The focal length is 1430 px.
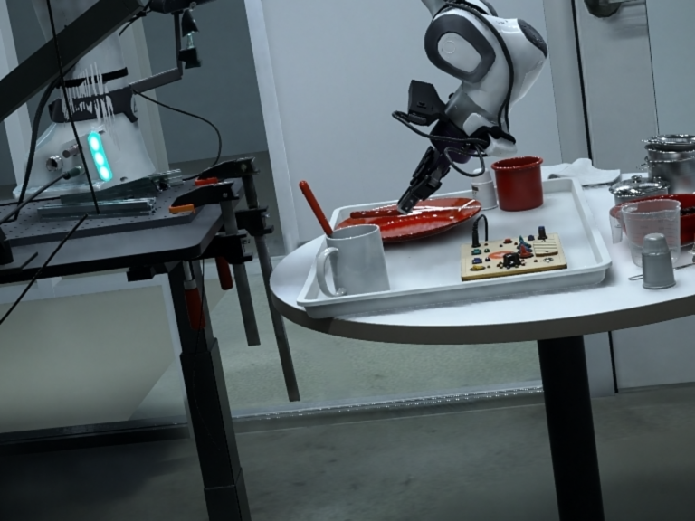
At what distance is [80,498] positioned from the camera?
3.512m

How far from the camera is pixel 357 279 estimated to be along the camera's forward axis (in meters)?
2.075

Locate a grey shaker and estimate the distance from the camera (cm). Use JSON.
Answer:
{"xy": [652, 260], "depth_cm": 191.8}

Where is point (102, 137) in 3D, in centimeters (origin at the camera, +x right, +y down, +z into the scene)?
(-37.3, -18.8, 217.8)

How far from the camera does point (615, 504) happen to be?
9.903 feet

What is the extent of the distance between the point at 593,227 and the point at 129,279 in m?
0.710

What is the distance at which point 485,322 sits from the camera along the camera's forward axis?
6.235 feet

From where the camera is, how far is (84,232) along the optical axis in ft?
6.930

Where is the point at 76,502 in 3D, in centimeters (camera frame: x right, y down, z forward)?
(-66.2, 59.2, 349.4)

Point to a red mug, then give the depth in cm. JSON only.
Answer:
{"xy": [528, 191], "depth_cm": 247.0}

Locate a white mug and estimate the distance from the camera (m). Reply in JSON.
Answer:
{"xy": [362, 241], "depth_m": 2.063}

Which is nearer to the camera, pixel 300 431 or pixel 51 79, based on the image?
pixel 51 79

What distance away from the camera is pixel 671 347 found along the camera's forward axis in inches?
141.94

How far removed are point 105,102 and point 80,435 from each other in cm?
187.3

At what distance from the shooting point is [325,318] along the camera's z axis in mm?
2049

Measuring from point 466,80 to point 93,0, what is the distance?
1.866ft

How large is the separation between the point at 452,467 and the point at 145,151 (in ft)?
4.607

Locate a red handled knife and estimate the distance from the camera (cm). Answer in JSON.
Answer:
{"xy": [362, 214], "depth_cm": 229.2}

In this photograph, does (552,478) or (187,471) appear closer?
(552,478)

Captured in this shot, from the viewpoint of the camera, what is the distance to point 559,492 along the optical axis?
2.392 metres

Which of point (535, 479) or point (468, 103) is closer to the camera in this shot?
point (468, 103)
